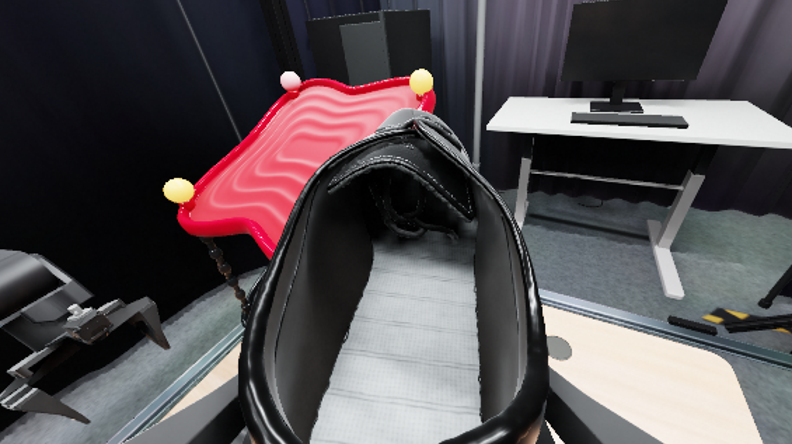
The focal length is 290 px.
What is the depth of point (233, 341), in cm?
135.3
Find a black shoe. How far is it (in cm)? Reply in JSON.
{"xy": [349, 342], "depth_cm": 12.3}
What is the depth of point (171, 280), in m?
1.446
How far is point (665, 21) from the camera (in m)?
1.238
